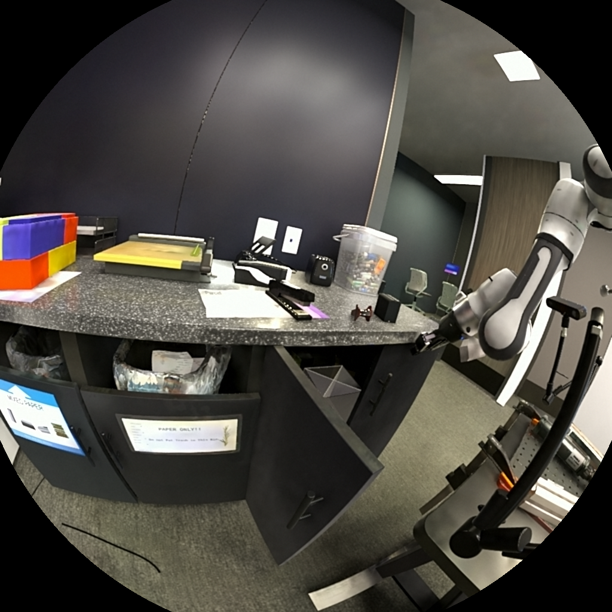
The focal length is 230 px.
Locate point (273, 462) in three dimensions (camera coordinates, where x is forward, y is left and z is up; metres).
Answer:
(0.403, 0.068, -0.329)

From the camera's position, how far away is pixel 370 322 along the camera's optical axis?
0.56 m

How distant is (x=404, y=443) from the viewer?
1.20 meters

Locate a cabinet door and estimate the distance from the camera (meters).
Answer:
(309, 485), 0.282 meters

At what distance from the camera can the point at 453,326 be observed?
46.1 centimetres

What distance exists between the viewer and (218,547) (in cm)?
45.9

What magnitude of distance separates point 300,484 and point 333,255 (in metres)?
0.97

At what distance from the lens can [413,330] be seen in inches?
22.70

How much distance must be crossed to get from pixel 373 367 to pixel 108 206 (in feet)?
3.63

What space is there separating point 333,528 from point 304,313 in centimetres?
93.6

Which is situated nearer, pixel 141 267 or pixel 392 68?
pixel 141 267

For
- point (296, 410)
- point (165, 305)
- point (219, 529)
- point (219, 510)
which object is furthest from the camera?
point (219, 510)

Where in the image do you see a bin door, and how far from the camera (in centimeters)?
(68, 406), 26.9 centimeters

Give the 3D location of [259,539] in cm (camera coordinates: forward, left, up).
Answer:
(53.7, 17.6, -88.8)

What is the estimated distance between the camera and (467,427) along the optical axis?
1.38 m

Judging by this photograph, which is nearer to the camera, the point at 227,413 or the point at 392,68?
the point at 227,413

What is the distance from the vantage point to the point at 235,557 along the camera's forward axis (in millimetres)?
437

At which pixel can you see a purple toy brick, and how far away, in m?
[57,236], 0.306 m

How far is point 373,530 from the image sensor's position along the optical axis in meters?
0.63

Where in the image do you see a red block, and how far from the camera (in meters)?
(47,276), 0.284 meters

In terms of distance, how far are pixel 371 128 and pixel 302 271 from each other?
84.5 centimetres
